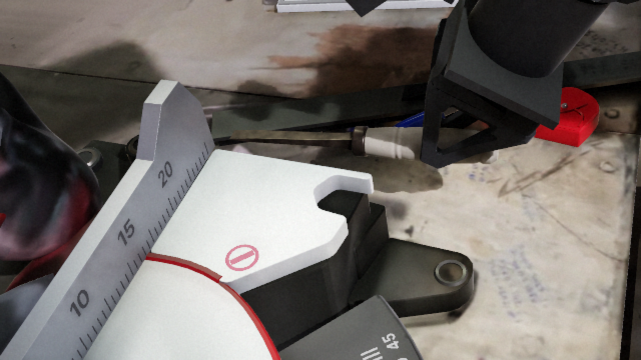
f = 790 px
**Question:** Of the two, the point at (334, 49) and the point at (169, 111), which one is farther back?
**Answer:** It would be the point at (334, 49).

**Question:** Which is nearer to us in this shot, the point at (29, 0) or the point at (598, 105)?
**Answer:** It looks like the point at (598, 105) is nearer.

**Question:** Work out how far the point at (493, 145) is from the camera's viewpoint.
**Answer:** Looks like 463 mm.

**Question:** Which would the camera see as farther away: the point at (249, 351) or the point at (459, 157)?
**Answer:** Looks like the point at (459, 157).

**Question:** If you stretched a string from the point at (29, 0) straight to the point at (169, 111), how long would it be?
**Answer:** About 504 mm.

